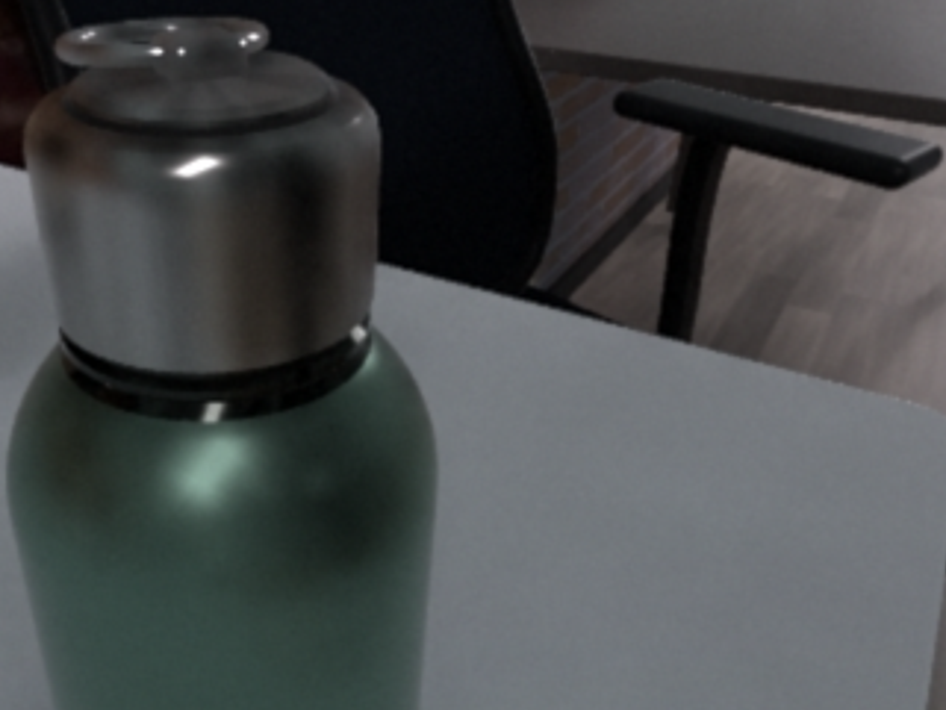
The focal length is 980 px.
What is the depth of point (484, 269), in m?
0.95
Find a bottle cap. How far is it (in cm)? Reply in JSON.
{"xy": [269, 231], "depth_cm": 11.0}
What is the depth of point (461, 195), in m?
0.90
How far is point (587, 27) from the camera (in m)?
1.11
